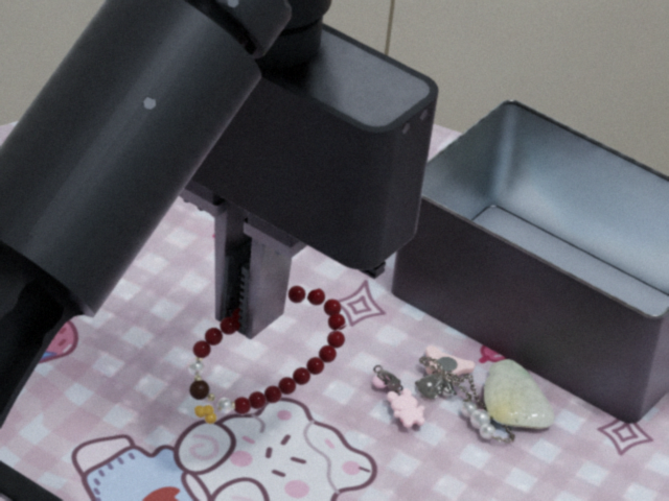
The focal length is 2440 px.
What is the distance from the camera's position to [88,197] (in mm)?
807

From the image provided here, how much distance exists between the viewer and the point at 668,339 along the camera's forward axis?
1.131m

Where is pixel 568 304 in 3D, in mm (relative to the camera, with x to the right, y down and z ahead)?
(109, 25, 1134)

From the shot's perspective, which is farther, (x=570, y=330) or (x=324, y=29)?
(x=570, y=330)

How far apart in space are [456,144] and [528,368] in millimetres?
117

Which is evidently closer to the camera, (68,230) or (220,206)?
(68,230)

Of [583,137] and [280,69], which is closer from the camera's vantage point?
[280,69]

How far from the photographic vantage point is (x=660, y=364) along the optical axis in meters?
1.138

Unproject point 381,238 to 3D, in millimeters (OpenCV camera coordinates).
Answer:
(19, -5, 980)

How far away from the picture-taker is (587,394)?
1.155 metres

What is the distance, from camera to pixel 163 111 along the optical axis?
0.815 meters

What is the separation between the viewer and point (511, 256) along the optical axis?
1141mm

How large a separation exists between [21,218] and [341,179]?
19.2 centimetres

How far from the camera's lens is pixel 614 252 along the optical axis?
123.2cm

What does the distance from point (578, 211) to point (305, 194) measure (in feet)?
0.938

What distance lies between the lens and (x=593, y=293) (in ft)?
3.677

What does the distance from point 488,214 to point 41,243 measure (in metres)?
0.491
